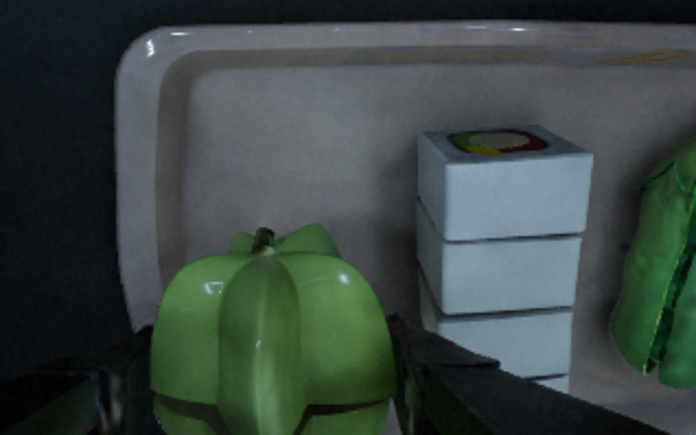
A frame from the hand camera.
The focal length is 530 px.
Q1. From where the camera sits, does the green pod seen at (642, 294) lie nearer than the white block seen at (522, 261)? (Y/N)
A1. N

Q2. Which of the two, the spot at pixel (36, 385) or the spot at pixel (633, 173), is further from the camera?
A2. the spot at pixel (633, 173)

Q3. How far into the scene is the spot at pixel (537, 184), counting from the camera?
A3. 13.5cm

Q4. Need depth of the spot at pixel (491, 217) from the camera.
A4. 13.8cm

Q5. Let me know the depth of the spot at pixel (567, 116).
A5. 16.7cm

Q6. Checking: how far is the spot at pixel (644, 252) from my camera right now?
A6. 16.9cm

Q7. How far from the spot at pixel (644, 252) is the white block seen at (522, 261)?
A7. 5.2cm

